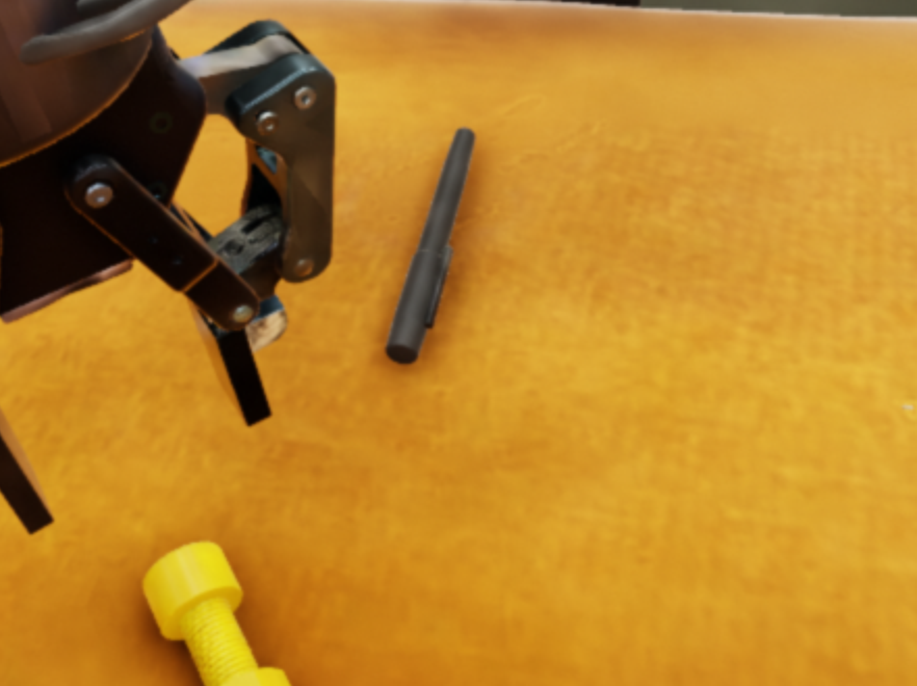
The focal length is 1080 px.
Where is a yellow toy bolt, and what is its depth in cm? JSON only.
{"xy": [196, 587], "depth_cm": 34.4}
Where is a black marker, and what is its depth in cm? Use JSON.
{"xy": [441, 227], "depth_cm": 46.4}
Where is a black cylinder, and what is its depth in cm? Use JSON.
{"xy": [425, 306], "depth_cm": 43.4}
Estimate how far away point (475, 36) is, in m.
0.592
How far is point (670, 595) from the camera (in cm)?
35.7
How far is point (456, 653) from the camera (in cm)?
35.2
